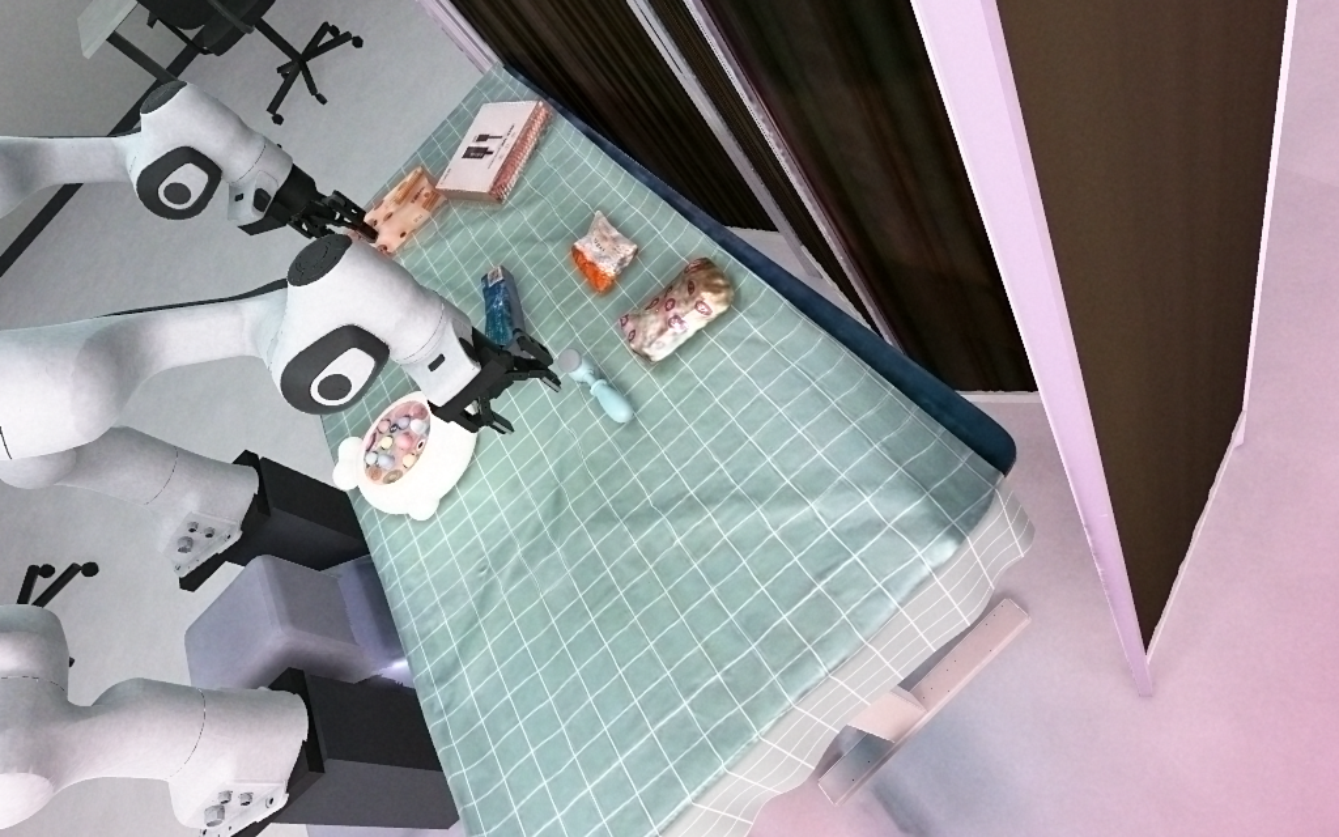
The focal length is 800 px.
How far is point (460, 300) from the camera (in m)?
1.367
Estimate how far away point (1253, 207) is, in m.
0.793
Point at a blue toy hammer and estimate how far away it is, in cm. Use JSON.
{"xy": [612, 404], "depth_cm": 104.2}
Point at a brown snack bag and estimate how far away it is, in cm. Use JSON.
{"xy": [681, 300], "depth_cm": 104.5}
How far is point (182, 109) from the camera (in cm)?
106.0
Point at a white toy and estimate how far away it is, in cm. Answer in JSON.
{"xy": [411, 474], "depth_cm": 116.6}
